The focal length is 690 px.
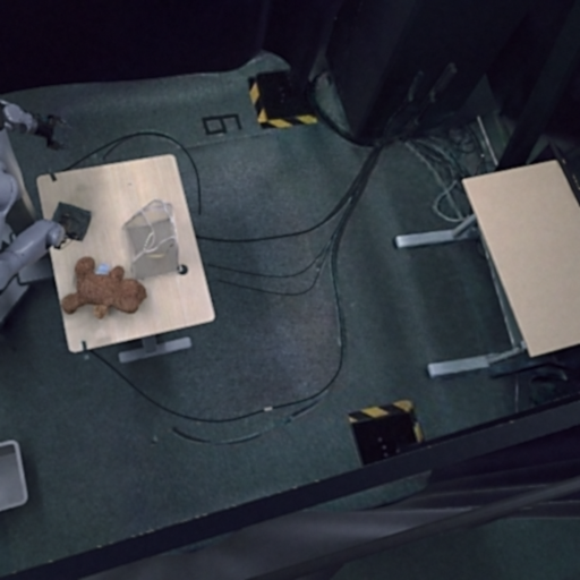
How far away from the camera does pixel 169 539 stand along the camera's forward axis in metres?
1.152

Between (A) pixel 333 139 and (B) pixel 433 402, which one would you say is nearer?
(B) pixel 433 402

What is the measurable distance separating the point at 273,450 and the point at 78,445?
92.2cm

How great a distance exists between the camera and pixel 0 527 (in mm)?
3087

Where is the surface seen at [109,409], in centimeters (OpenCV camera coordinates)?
(-86.7, 57.3, 331.6)

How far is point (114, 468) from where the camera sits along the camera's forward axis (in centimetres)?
323.7

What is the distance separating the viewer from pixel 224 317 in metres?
3.543

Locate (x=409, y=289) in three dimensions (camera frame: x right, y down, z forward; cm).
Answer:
(64.8, -0.3, 374.9)

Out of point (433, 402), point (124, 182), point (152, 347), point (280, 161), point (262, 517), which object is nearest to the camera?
point (262, 517)

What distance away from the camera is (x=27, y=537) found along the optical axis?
121.68 inches

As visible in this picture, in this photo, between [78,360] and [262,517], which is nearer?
[262,517]

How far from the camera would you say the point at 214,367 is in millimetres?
3456

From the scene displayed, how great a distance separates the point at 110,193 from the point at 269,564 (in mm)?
1787

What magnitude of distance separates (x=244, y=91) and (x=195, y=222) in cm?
87.4

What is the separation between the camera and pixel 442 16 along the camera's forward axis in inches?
117.52

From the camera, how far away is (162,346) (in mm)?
3413

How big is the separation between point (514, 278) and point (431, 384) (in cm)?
79.3
